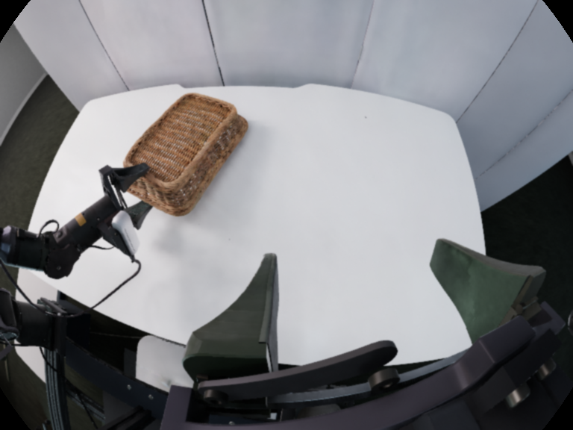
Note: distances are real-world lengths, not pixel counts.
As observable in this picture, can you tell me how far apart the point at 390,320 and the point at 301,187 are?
12.79 inches

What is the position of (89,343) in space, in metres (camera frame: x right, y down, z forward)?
(-1.286, 0.837, 0.946)

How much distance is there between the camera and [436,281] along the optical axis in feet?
1.32

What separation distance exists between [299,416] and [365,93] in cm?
76.3

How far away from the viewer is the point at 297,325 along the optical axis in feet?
1.25

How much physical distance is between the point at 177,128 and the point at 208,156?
0.10 metres

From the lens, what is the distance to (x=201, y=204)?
18.22 inches

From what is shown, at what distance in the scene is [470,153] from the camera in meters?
0.76

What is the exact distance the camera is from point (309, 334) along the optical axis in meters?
0.38

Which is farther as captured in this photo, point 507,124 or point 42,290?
point 42,290

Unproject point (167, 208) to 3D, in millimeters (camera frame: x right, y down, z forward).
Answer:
(-224, -12, 394)

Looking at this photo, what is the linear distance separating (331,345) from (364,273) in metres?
0.15

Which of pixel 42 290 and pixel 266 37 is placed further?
pixel 42 290

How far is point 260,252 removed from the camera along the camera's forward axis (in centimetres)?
42.9

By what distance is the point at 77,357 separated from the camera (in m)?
0.28

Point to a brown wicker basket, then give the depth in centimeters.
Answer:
(160, 189), 36.4 centimeters

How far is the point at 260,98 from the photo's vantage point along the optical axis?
57.0 cm

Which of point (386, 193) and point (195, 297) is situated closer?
point (195, 297)
